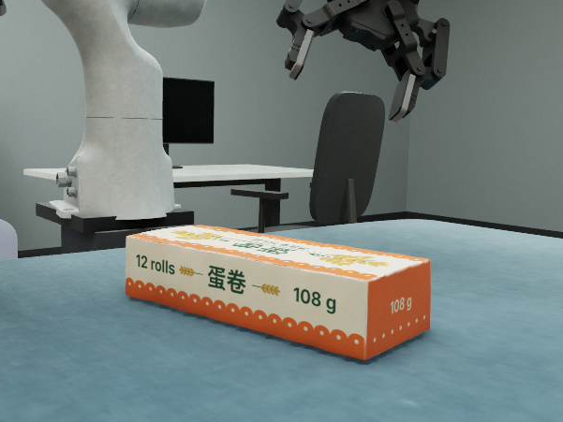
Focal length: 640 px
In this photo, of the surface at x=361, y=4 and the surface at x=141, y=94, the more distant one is the surface at x=141, y=94.
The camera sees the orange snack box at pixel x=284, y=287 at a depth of 41.4 cm.
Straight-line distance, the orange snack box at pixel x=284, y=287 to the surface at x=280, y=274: 0.9 cm.
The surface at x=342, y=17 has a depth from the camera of 53.5 cm.
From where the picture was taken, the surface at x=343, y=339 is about 39.1 cm away.
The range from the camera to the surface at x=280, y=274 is 41.5 cm.
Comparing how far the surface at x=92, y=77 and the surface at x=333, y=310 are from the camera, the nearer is the surface at x=333, y=310.
